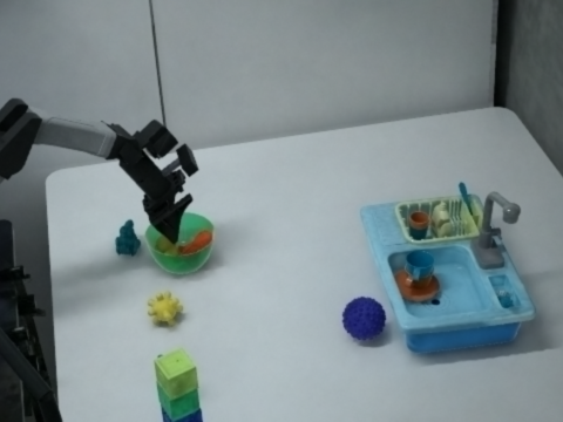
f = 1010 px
Q1. The blue toy sink located at (470, 283) — depth in cm?
A1. 210 cm

Q2. Can you tell me whether the grey toy faucet located at (481, 249) or the surface at (485, 144) is closer to the camera?
A2. The grey toy faucet located at (481, 249)

Q3. Work out how far the purple blue ball located at (355, 315) is from the camera's viewpoint. Measure in cm.
A3. 199 cm

Q4. Compute the depth of the yellow green block located at (171, 375) in camera coordinates. Measure in cm.
A4. 168 cm

Q5. The surface at (157, 208) or the surface at (312, 143): which one is farther away from the camera?
A5. The surface at (312, 143)

Q6. depth of the surface at (279, 203)
Measure in cm.
A6. 240 cm

